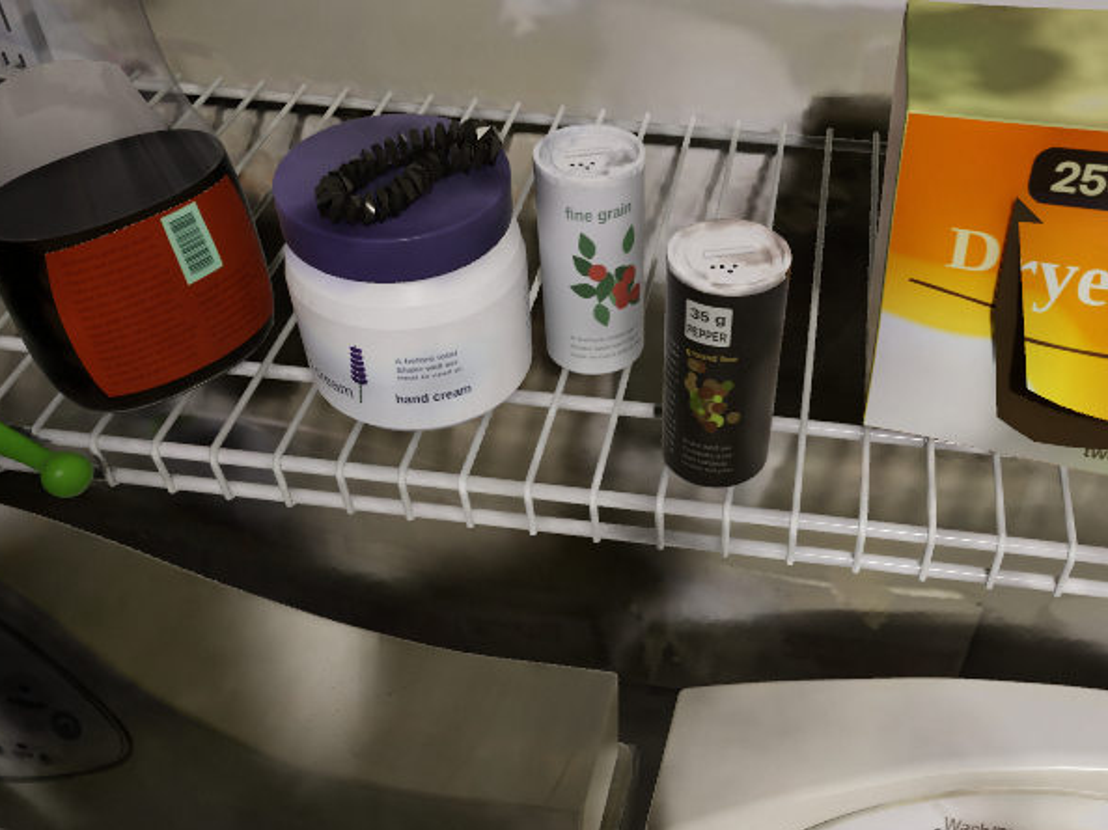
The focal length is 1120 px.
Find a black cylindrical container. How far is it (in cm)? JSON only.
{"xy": [726, 403], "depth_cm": 38.6}
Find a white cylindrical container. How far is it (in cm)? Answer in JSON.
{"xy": [590, 230], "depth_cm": 41.3}
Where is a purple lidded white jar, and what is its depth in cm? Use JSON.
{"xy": [437, 377], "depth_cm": 42.0}
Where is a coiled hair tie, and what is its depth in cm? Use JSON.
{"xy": [334, 183], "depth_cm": 38.6}
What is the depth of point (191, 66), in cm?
66.9
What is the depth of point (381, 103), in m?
0.626
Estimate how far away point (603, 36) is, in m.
0.619
